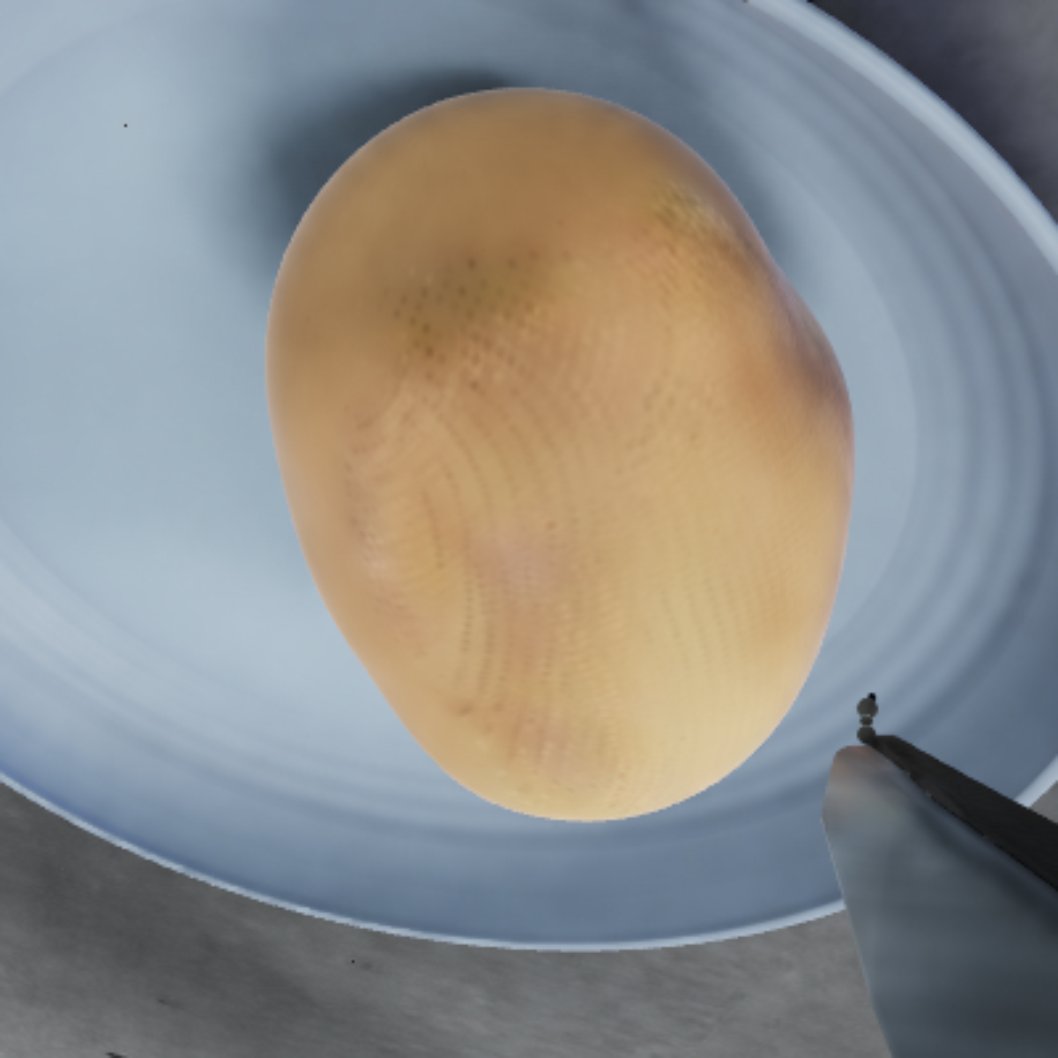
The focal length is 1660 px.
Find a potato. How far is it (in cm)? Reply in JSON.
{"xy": [503, 324], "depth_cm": 15.7}
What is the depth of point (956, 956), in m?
0.110
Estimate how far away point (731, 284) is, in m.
0.160
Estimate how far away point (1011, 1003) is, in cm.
10.4
